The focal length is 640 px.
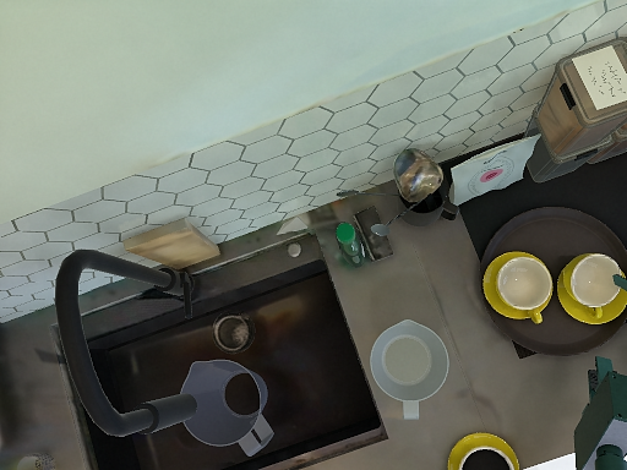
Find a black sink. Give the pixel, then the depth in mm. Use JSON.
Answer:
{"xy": [114, 395], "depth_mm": 1451}

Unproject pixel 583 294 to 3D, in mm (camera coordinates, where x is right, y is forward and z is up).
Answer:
(493, 1167, -108)

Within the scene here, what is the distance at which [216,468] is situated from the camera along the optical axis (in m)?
1.415

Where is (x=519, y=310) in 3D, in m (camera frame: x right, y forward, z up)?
(0.383, 1.187, -0.140)

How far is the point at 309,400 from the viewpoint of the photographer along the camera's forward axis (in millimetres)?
1417

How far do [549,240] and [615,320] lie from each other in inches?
7.27

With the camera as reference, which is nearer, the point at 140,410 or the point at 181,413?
the point at 140,410

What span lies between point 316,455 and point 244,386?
0.282m

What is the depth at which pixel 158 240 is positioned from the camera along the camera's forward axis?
41.06 inches

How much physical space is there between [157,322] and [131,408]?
0.243 meters

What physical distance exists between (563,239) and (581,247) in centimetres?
3.4

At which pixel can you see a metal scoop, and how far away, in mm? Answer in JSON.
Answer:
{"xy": [409, 176], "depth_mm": 1149}

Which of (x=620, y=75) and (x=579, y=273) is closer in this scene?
(x=620, y=75)

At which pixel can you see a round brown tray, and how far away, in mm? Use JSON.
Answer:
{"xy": [573, 238], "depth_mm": 1209}

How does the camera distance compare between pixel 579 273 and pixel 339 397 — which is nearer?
pixel 579 273

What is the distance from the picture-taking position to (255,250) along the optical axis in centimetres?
128.5

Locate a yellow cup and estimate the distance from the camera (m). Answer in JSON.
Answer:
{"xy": [578, 277], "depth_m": 1.173}

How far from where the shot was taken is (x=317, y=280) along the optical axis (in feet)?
4.790

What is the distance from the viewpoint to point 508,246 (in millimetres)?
1220

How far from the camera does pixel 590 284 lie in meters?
1.173

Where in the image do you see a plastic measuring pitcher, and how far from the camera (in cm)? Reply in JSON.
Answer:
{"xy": [391, 367], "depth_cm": 121.3}

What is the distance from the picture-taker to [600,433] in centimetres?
92.0
